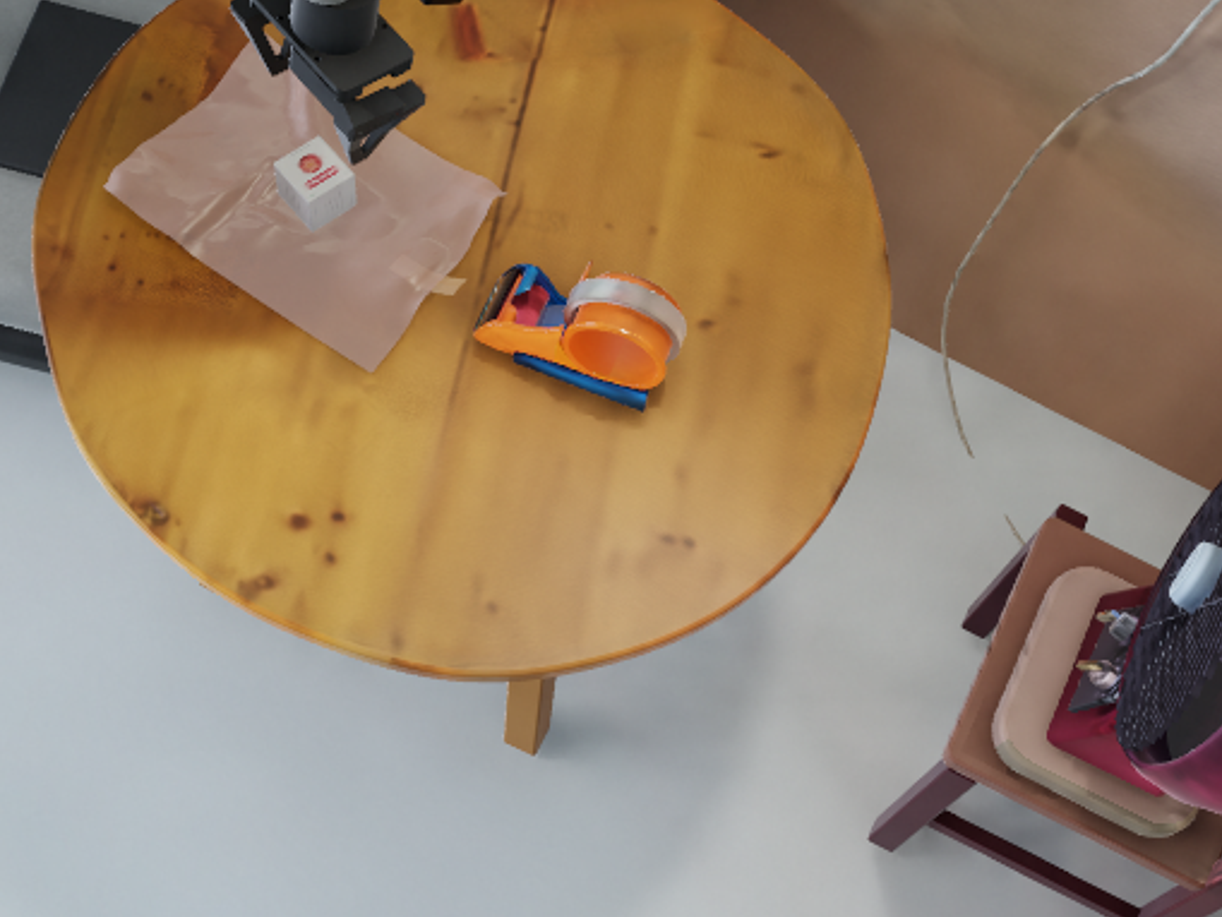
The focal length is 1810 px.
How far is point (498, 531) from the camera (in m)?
1.327
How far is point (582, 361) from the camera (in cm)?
135.5
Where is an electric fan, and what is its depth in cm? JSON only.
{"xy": [1182, 678], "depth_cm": 127.3}
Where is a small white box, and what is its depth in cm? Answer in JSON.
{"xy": [313, 169], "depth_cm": 136.9}
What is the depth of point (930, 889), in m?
1.843
